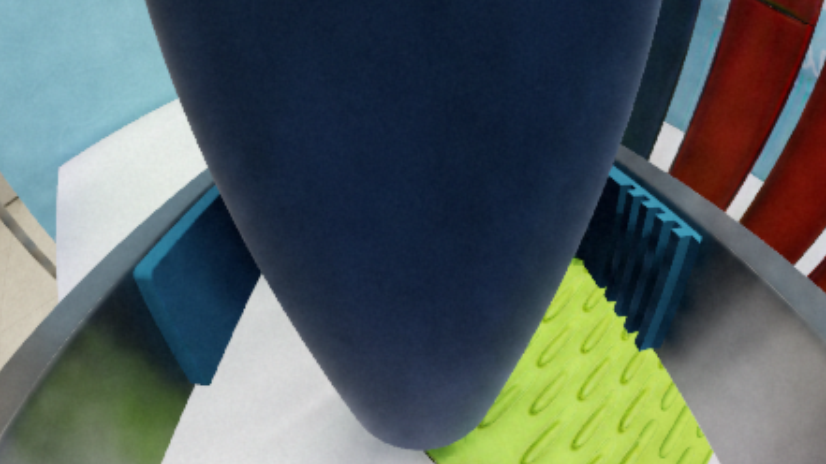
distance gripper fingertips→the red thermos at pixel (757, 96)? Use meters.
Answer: 0.238 m.
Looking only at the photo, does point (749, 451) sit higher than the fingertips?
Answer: No.
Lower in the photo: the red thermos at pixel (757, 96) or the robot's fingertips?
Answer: The robot's fingertips.
